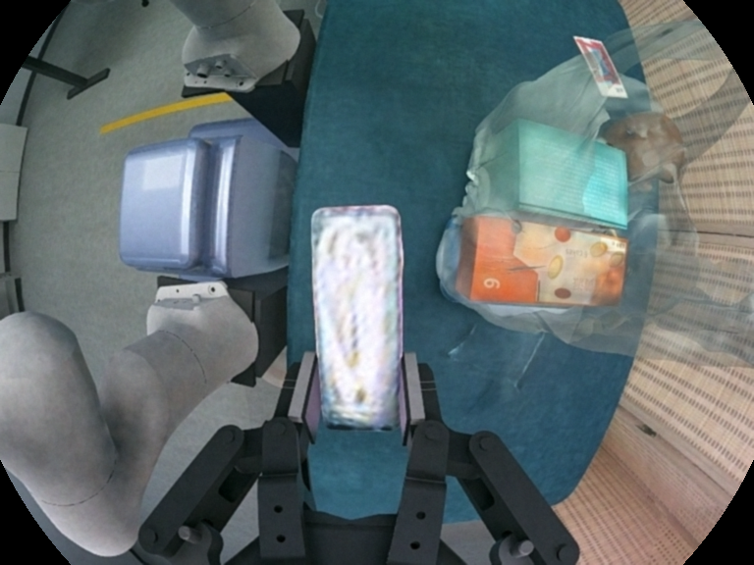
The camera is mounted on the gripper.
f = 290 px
Q: Operator question: is the clear plastic bag near (638, 304) to the gripper's left in this view? Yes or no?
A: No.
Q: How far ahead, along the approach direction, is the clear plastic bag near (638, 304) from the gripper fingers in inches? Tell me briefly.
A: 0.3 inches.
